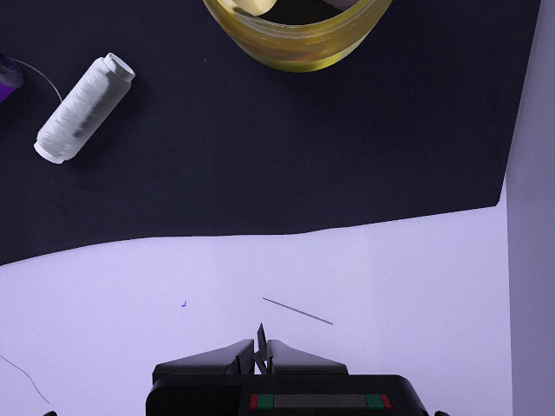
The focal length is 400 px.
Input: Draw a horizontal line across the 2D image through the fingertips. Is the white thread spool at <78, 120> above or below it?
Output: above
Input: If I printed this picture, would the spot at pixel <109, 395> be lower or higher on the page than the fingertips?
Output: lower
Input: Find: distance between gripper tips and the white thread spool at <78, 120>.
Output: roughly 13.7 centimeters
